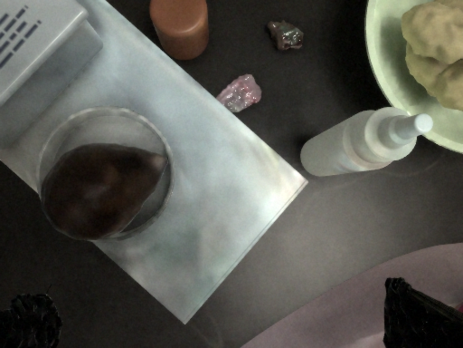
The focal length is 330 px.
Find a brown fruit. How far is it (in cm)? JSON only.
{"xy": [118, 187], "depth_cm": 13.3}
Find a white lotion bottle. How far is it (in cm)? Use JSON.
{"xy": [380, 144], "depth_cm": 17.2}
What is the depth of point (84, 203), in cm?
12.7
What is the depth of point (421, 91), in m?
0.298
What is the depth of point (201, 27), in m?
0.250
